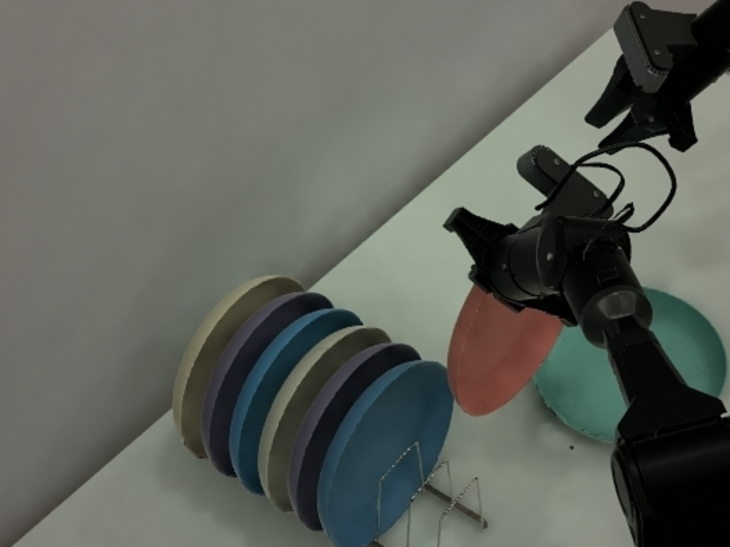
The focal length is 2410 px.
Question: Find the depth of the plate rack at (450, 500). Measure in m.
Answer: 2.36

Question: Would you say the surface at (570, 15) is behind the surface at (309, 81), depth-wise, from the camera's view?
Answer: Yes.

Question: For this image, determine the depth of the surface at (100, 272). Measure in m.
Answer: 2.28

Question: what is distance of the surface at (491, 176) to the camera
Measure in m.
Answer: 2.64

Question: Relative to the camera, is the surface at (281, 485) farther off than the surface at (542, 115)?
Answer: No.

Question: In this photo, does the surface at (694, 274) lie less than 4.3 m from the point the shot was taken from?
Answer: Yes.

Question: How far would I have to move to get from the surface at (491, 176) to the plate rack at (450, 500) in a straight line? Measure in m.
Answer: 0.44

